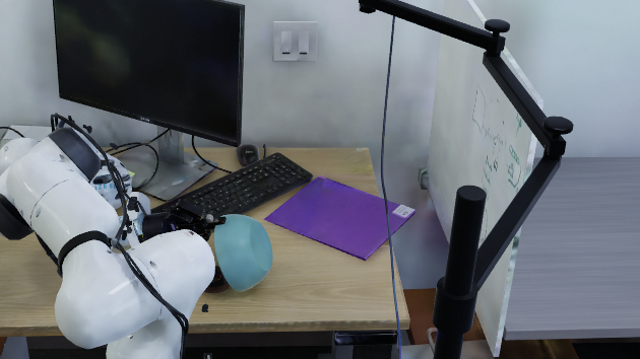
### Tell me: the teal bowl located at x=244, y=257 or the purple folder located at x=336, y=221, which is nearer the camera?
The teal bowl.

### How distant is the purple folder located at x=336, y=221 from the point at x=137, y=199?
1.7 ft.

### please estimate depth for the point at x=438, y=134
8.1 ft.

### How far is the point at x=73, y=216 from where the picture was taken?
4.5 ft.

